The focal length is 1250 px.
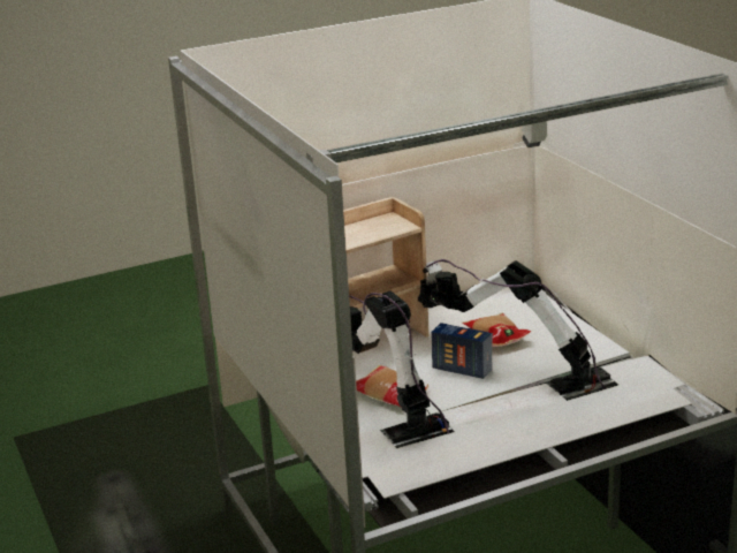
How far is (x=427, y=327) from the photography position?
14.782 feet

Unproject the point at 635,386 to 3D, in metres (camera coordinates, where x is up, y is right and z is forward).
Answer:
(-0.365, 0.884, 4.130)

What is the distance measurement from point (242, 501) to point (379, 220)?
3.899ft

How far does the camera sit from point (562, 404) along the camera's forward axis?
4.048 meters

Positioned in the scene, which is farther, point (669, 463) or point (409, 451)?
point (669, 463)

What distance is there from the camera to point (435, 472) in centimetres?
373.2

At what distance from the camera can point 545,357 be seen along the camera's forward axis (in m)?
4.341

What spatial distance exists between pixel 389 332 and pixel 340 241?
0.837 metres

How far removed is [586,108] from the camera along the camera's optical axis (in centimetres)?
349.8

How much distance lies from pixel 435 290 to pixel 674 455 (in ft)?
3.267

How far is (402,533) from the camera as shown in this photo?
11.571 ft

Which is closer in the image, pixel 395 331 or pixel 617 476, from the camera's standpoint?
pixel 395 331

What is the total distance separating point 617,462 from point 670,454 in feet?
1.920

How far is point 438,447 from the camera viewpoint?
151.81 inches

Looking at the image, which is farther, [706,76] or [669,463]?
[669,463]

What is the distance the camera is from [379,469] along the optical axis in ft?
12.347

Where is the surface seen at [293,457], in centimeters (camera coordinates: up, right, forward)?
(-71.6, -29.8, 491.6)
